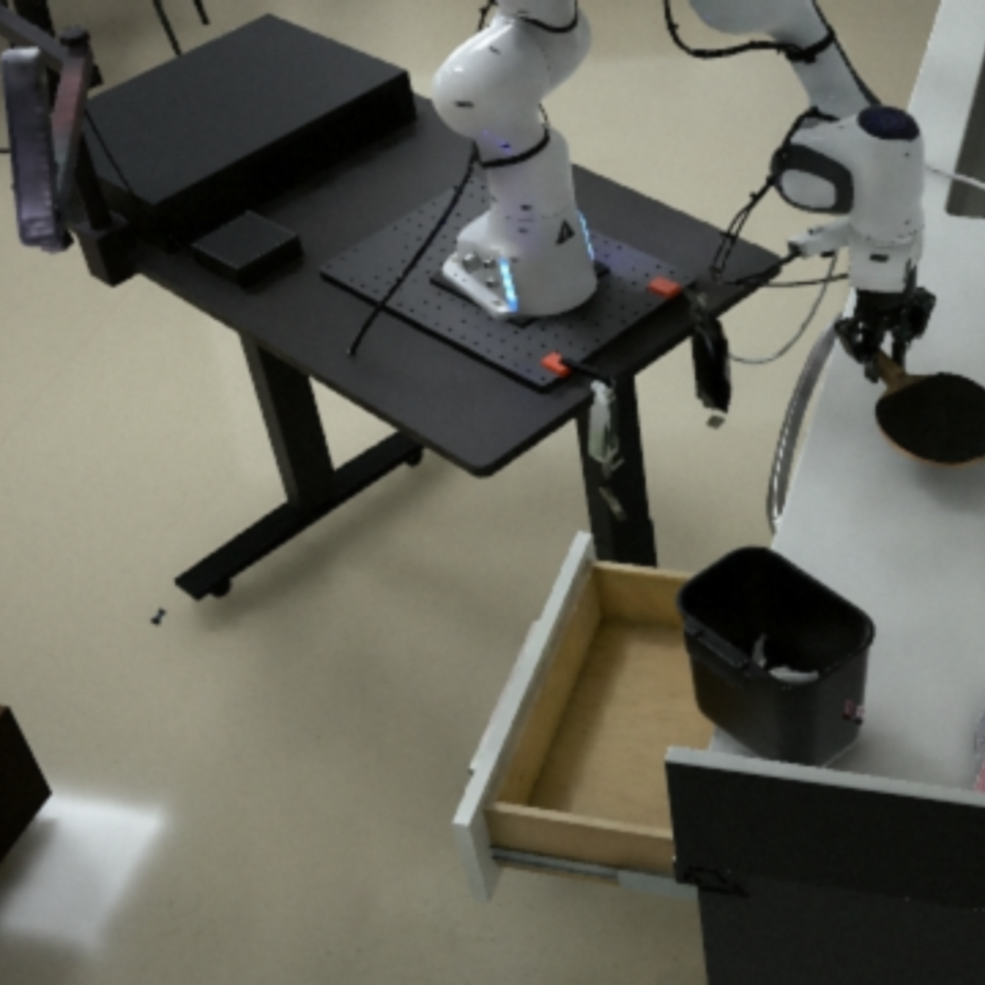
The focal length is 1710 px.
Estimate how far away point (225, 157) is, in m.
2.523
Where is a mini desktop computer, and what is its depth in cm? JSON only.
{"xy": [272, 250], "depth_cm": 242.8}
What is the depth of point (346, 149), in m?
2.664
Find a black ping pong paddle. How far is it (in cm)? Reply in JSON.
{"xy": [915, 409], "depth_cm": 207.8}
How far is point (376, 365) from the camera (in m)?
2.274
